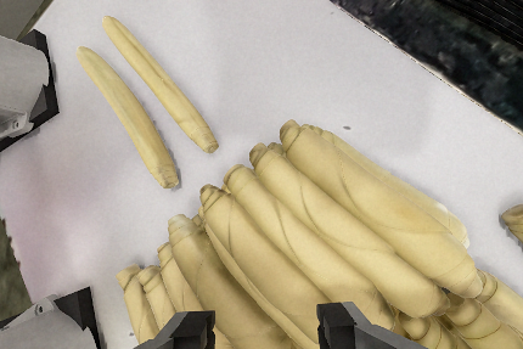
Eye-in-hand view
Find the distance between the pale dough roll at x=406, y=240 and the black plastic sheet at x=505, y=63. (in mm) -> 194 millimeters
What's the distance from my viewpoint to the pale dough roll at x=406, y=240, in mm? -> 131 millimeters
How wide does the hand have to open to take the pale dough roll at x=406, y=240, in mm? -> 36 millimeters
